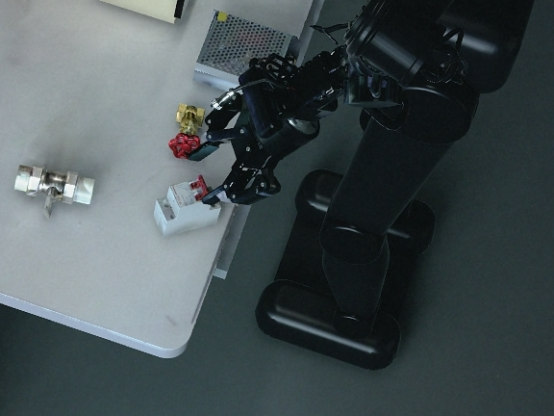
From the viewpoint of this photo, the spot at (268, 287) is 12.3 feet away.
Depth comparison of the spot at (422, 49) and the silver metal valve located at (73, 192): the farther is the silver metal valve located at (73, 192).
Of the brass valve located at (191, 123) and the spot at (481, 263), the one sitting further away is the spot at (481, 263).
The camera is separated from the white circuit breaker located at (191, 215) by 9.6 feet.
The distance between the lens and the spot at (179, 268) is 9.6 feet.
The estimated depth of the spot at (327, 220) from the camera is 11.3 feet.
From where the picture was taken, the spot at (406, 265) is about 12.6 feet away.
